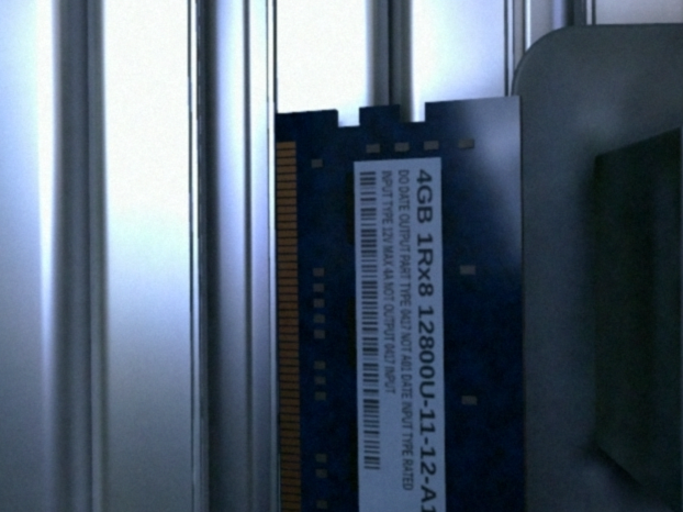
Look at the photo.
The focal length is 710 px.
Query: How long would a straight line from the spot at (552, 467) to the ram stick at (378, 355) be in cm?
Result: Going straight from the spot at (552, 467) to the ram stick at (378, 355) covers 2.4 centimeters.
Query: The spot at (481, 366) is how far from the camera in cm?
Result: Looking through the camera, the spot at (481, 366) is about 8.2 centimeters away.
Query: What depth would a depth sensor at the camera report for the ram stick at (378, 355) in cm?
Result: The range from the camera to the ram stick at (378, 355) is 8.5 centimeters.
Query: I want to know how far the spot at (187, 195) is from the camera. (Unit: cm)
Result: The distance from the camera to the spot at (187, 195) is 9.1 centimeters.
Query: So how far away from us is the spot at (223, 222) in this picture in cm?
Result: Along the camera's viewing axis, the spot at (223, 222) is 10.4 centimeters out.
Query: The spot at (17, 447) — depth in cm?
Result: The camera is separated from the spot at (17, 447) by 9.2 centimeters.
